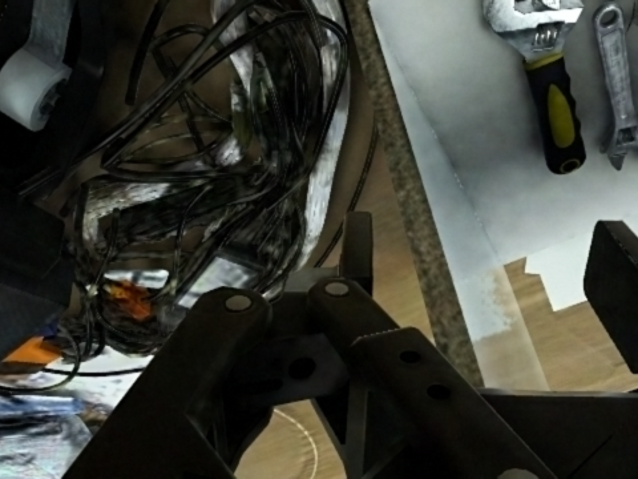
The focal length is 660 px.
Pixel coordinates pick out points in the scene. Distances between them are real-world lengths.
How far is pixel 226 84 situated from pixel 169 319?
0.243 m

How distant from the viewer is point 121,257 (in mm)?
495

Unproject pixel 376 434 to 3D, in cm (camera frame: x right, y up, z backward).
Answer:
(1.0, -3.2, -10.8)

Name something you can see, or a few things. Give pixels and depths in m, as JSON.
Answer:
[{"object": "adjustable wrench", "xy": [566, 155], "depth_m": 0.441}, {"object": "tangled cables", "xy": [286, 100], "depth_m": 0.402}, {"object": "silver wrench", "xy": [633, 125], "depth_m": 0.442}]

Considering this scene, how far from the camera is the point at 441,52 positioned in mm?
389

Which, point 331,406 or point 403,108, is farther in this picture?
point 403,108

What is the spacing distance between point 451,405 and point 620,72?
15.11 inches

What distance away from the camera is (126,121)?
35.2 cm

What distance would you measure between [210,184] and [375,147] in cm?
11.7

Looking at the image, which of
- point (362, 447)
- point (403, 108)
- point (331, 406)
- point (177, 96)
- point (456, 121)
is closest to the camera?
point (362, 447)

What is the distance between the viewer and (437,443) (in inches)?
3.32

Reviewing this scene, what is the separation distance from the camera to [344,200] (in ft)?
1.650

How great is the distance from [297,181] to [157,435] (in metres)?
0.347

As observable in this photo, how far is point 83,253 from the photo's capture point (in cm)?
47.2

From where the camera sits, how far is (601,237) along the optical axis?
0.527 feet

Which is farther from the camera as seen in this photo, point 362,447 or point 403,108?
point 403,108

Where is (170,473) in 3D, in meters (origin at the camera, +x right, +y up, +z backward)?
(-0.019, -0.030, -0.085)

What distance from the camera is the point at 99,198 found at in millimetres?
456
